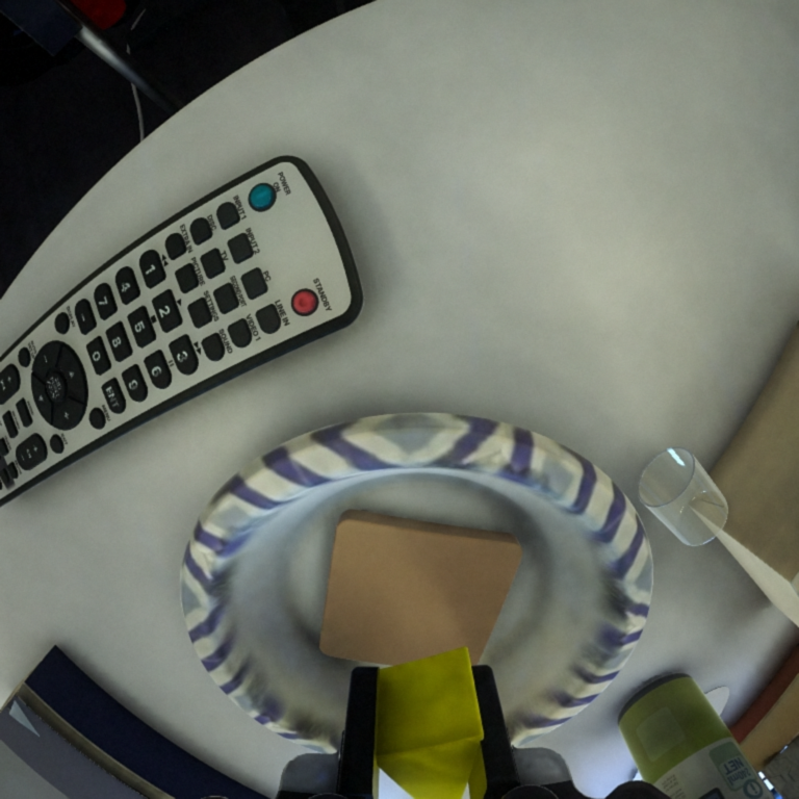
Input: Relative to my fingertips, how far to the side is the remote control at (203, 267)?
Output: Probably 57 mm left.
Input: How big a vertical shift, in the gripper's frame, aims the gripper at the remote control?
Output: A correction of 107 mm up.
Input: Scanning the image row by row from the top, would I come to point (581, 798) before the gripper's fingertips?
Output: No.
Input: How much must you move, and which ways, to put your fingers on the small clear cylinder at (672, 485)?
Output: 99 mm right, 34 mm up and 49 mm forward to reach the small clear cylinder at (672, 485).
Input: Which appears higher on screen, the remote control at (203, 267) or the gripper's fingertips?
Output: In the picture, the remote control at (203, 267) appears higher than the gripper's fingertips.
